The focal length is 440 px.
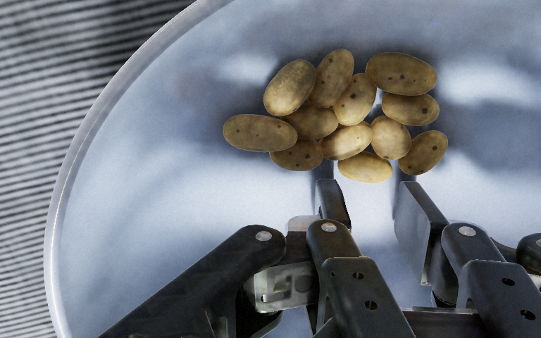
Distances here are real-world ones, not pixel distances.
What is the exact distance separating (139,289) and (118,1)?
89 millimetres

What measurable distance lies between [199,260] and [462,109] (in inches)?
4.00

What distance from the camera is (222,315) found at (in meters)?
0.10

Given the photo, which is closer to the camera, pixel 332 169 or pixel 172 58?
pixel 172 58

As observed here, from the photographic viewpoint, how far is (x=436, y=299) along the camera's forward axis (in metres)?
0.13

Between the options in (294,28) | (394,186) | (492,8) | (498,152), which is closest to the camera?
(492,8)

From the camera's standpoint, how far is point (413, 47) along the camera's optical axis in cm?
13.7

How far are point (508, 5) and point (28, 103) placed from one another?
0.14 meters

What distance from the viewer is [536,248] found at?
0.11 meters

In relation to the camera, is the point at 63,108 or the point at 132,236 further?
the point at 63,108

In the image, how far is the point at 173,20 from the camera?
7.3 centimetres

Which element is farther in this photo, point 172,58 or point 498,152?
point 498,152

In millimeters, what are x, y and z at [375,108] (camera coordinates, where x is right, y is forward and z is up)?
(37, 155, 21)

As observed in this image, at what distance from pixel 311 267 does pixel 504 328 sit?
0.05 metres

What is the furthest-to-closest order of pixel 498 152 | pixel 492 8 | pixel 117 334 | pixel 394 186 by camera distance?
pixel 394 186, pixel 498 152, pixel 492 8, pixel 117 334

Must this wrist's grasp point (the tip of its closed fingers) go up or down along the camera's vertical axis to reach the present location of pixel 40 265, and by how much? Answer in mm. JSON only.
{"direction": "down", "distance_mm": 26}

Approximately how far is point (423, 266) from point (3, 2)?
0.15 metres

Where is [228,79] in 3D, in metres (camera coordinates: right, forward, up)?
(-0.013, 0.136, 0.028)

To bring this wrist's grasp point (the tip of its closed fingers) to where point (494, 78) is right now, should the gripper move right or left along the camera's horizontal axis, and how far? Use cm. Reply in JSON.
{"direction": "right", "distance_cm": 3.1}

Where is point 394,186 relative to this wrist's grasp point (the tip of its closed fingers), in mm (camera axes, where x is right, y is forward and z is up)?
(11, 1, 5)

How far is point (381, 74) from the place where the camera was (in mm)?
137

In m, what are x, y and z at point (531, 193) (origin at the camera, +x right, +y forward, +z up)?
(0.085, 0.144, -0.008)

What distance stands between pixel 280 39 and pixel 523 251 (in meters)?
0.09

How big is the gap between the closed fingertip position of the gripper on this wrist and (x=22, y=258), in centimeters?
13.5

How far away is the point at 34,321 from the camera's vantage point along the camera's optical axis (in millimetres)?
186

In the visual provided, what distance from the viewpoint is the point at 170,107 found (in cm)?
12.5

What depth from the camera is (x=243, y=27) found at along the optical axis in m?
0.11
